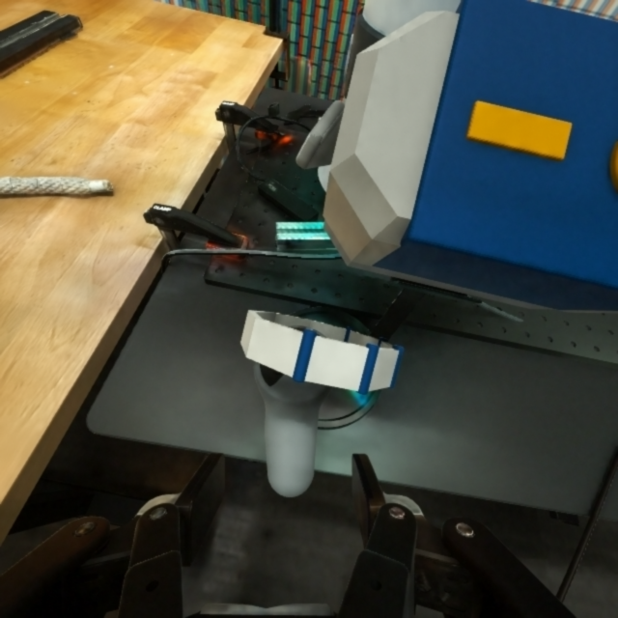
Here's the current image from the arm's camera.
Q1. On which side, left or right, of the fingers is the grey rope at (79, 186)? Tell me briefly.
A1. My answer: left.

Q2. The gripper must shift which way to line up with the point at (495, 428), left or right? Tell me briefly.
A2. I'd say right.

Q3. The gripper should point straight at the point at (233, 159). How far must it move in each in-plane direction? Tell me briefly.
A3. Correction is 0.099 m left and 0.289 m up.

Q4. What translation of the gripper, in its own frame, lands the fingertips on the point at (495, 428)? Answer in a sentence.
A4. Move the gripper 0.178 m right, 0.031 m down and 0.113 m forward.

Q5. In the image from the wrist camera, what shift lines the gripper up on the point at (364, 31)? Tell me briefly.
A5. It needs 0.052 m right and 0.289 m up.

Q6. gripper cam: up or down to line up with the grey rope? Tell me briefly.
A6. Should be up.

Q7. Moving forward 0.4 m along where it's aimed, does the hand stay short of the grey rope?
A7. Nope

